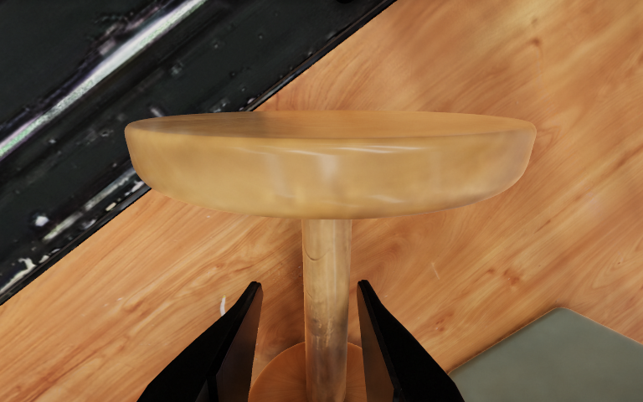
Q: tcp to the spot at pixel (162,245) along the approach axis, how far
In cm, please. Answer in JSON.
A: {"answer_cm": 4}
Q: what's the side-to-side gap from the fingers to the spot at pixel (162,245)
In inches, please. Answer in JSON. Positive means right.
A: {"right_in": -4}
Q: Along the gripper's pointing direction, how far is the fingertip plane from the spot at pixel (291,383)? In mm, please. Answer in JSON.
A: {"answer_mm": 7}
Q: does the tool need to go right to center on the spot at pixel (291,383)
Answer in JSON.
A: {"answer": false}
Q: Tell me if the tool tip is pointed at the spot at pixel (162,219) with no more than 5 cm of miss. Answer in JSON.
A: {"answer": false}
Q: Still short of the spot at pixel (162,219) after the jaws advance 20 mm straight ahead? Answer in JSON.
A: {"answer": true}
